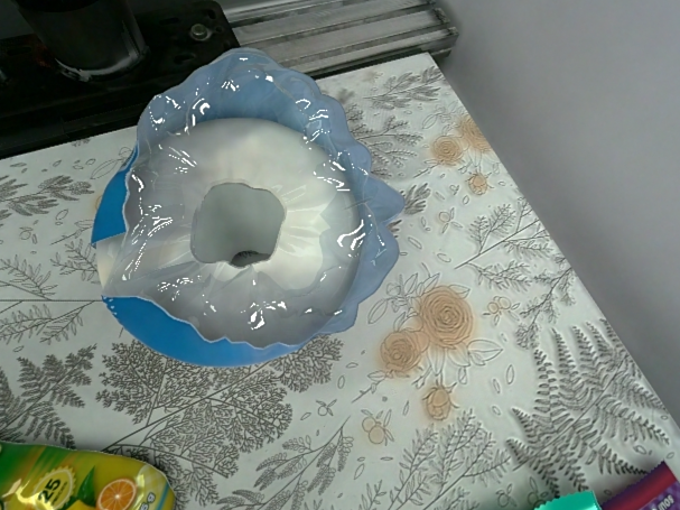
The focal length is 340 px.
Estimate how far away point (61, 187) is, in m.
0.24
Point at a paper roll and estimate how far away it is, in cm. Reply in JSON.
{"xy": [150, 234], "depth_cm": 11.9}
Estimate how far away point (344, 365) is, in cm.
22.4
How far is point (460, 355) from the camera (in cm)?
23.7
